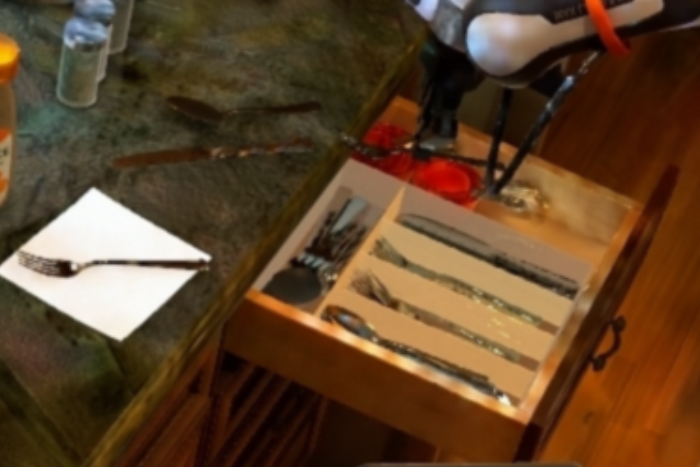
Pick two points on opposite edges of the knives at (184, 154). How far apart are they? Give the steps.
Actual size ≈ 22.3 cm
Edge pixels: (112, 161), (313, 143)
Apparent size = √((313 - 112)² + (161 - 143)²) = 202 px
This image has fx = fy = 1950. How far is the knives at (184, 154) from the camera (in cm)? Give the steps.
Distance from the camera = focal length · actual size / apparent size = 1950 · 22.3 / 202 = 215.3 cm
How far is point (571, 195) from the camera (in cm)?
238.5
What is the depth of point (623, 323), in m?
2.259
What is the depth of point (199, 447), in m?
2.163
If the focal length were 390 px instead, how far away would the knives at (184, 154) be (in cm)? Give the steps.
Distance from the camera = focal length · actual size / apparent size = 390 · 22.3 / 202 = 43.1 cm
